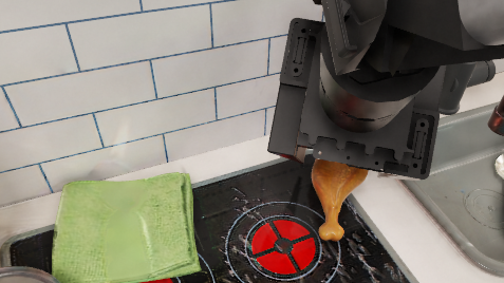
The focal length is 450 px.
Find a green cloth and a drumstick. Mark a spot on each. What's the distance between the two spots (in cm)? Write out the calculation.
Green cloth: pixel (128, 236), depth ≈ 34.1 cm
Drumstick: pixel (332, 191), depth ≈ 36.8 cm
Difference in the image plane ≈ 16.2 cm
Depth difference = 36.8 − 34.1 = 2.7 cm
Straight-line distance = √(difference in the image plane² + depth difference²) = √(16.2² + 2.7²) = 16.4 cm
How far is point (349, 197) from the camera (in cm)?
39.8
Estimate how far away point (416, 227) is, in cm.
38.7
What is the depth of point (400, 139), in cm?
30.5
